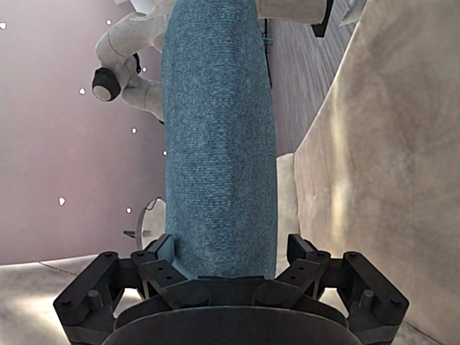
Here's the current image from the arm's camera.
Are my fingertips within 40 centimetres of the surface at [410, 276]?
Yes.
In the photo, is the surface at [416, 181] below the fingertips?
No.
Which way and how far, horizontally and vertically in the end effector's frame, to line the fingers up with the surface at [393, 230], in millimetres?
257 millimetres to the right; 42 millimetres down.
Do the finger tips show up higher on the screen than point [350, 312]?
Yes.
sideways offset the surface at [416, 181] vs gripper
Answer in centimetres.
25.5 centimetres to the right.
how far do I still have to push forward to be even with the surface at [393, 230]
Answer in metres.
0.105 metres.
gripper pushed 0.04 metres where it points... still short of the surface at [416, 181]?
Yes.
